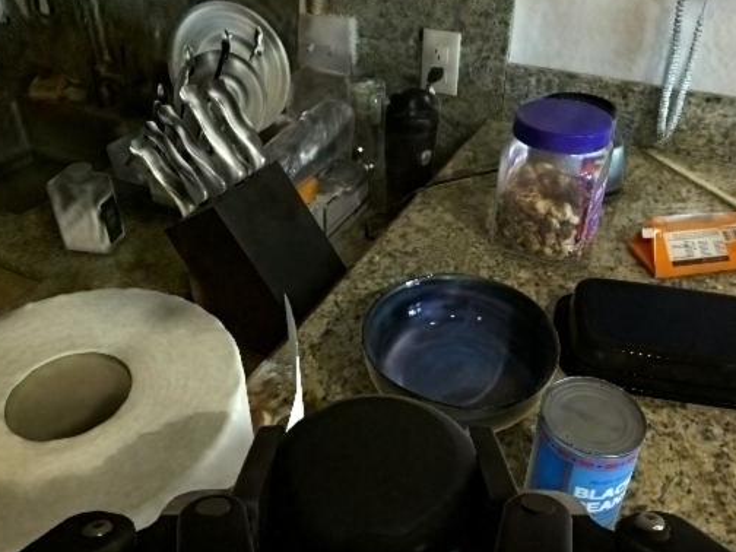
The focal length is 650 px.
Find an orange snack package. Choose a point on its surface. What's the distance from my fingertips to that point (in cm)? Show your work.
Where the fingertips would meet: pixel (374, 459), depth ≈ 16.2 cm
Orange snack package: pixel (707, 248), depth ≈ 80.3 cm
Forward = object depth - fingertip depth = 80.3 - 16.2 = 64.1 cm
Right of the fingertips ≈ 41.1 cm
Down from the fingertips ≈ -4.2 cm
Total distance = sqrt(forward^2 + right^2 + down^2) = sqrt(64.1^2 + 41.1^2 + (-4.2)^2) = 76.3 cm
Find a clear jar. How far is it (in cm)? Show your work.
Location: (557, 219)
Opposite edges: (495, 192), (601, 205)
Size in pixels = sqrt((601 - 495)^2 + (205 - 192)^2) = 107 px
Real size ≈ 13.3 cm
Depth = focal length * real size / size in pixels = 650 * 13.3 / 107 = 80.8 cm
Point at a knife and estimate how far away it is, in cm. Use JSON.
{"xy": [178, 129], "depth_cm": 77.2}
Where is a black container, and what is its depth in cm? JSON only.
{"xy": [682, 358], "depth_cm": 61.7}
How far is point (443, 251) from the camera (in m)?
0.836
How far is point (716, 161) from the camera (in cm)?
105.2
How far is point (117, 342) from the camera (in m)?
0.283
